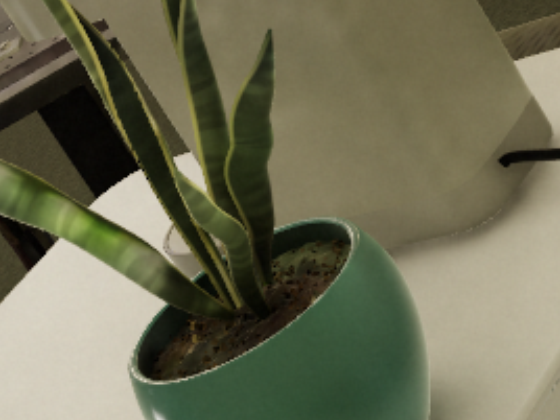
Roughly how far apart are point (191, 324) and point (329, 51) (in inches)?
7.79

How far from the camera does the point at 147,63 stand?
1311mm

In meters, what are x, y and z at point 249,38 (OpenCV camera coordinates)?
(-0.017, -0.097, 1.257)

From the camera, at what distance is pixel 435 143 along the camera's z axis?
1245 millimetres

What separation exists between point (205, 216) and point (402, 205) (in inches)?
11.18

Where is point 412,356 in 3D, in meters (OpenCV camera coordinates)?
(0.062, 0.069, 1.060)

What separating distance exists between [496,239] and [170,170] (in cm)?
24.6

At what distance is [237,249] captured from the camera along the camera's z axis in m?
1.033

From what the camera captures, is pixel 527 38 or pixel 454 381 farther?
pixel 527 38

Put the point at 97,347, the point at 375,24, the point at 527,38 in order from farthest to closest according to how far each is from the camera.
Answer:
the point at 527,38 → the point at 97,347 → the point at 375,24

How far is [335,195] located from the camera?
1.301 m

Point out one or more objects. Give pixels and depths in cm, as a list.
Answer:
- green plant (249, 412): 102.7 cm

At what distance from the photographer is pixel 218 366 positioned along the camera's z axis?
102.9 centimetres

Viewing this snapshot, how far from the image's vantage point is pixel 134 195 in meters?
1.659

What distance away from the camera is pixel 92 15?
130.9 centimetres

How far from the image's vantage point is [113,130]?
7.852 feet

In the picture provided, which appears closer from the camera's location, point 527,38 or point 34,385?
point 34,385

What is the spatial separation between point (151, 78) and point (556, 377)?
34.8cm
